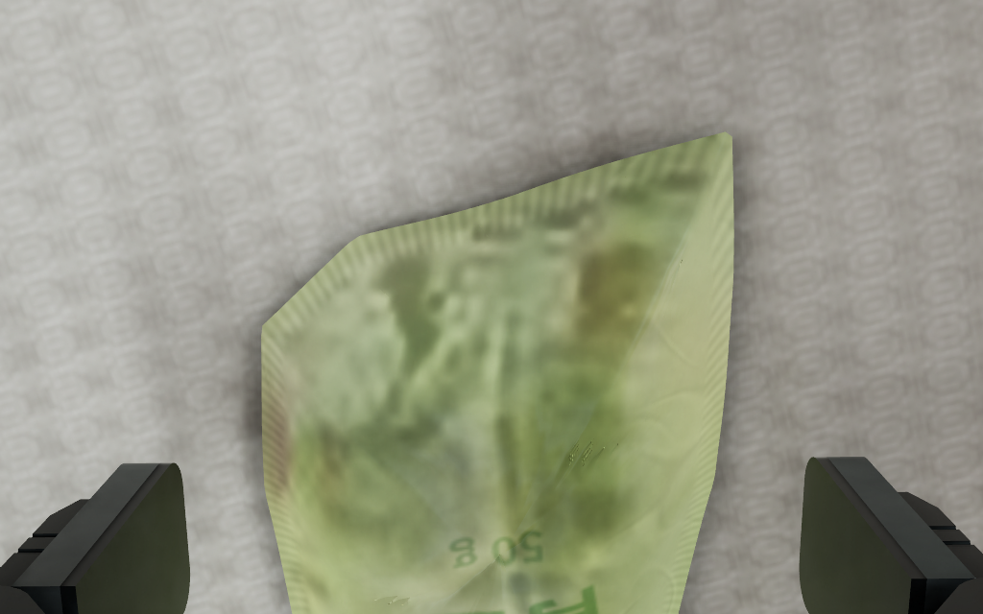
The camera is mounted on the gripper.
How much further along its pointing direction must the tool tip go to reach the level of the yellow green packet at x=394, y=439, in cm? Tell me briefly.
0.6 cm more.
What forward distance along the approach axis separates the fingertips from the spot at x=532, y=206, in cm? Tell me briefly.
Around 2.5 cm forward.
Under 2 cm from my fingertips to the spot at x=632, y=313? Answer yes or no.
no
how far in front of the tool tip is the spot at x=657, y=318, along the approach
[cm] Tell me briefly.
Approx. 1.0 cm.
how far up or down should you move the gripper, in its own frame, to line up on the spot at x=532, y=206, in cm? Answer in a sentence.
Go 4.0 cm up.
